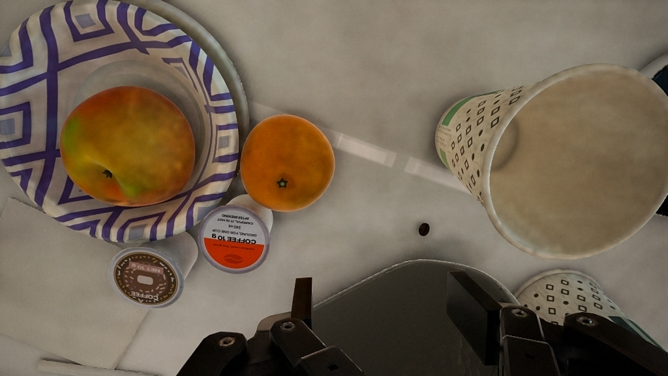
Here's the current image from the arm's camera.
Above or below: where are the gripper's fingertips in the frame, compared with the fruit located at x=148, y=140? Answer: below
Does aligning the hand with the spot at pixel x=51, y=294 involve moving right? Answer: no
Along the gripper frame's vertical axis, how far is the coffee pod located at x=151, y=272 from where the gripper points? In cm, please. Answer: down by 1.8 cm
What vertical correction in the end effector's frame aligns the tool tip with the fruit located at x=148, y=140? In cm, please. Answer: up by 7.1 cm
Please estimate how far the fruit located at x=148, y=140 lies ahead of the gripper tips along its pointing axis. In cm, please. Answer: 5.1 cm
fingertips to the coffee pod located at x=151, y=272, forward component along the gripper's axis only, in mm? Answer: 73 mm
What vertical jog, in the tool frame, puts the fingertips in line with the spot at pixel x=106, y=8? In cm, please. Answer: up by 14.5 cm
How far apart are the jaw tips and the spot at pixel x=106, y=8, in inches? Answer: 8.5 in
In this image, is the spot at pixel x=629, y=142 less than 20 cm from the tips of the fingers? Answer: yes
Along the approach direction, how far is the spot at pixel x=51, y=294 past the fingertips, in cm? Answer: 12.6 cm
